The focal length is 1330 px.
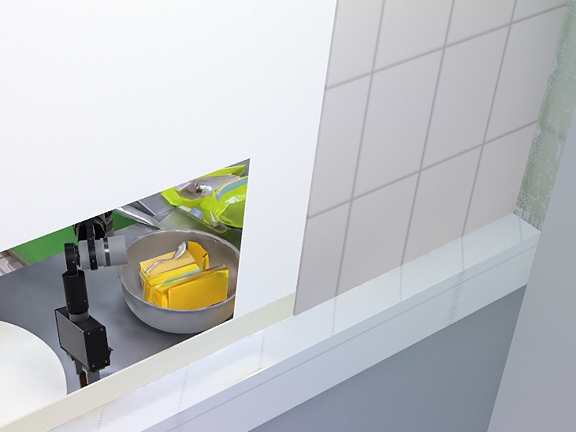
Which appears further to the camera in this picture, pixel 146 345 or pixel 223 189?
pixel 223 189

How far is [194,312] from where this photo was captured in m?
2.886

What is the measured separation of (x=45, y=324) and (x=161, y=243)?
33.9 centimetres

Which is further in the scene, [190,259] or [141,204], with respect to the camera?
[141,204]

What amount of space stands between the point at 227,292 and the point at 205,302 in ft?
0.272

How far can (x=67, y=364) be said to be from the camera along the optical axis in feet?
9.326

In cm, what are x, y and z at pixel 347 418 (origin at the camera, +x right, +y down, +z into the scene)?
(13.3, 45.8, 299.8)

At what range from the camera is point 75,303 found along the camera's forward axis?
99.96 inches

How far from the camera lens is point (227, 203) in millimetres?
3131

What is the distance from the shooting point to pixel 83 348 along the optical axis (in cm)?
253.6

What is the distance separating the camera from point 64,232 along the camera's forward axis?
3.918 m

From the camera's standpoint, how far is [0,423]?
268.0 cm

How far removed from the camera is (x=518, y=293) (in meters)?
3.242

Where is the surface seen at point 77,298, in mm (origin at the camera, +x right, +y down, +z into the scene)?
(-402, 157, 2536)

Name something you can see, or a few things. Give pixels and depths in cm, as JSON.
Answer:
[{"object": "yellow pack", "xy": [202, 265], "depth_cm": 302.7}]

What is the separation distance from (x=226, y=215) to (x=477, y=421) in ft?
2.960

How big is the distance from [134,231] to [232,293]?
33.9 centimetres

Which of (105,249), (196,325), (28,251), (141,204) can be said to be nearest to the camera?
(105,249)
